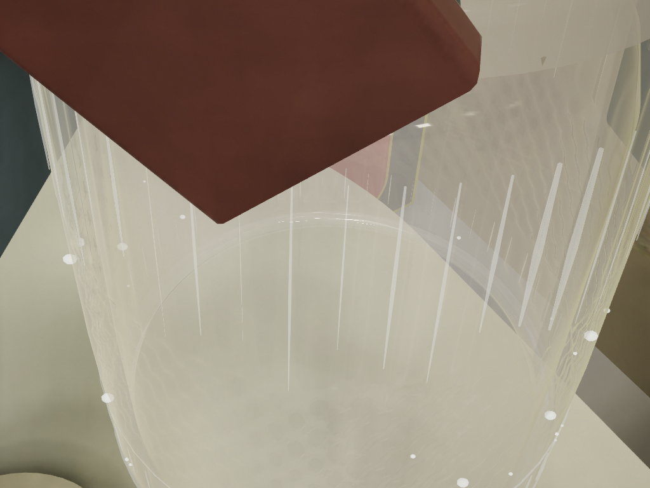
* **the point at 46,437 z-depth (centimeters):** 23.1
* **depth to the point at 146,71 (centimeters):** 4.0
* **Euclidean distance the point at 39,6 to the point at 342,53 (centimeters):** 1.6
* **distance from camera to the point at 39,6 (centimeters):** 3.7
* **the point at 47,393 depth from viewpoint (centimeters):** 24.2
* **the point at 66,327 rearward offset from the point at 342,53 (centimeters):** 22.4
